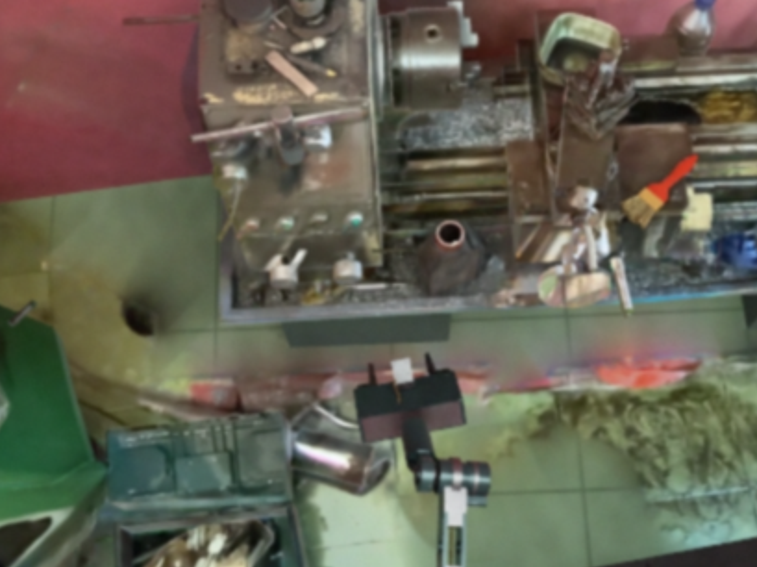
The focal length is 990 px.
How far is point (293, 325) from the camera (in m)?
2.11
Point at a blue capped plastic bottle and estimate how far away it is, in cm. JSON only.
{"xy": [698, 37], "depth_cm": 156.6}
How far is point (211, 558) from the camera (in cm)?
201.7
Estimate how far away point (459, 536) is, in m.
1.26
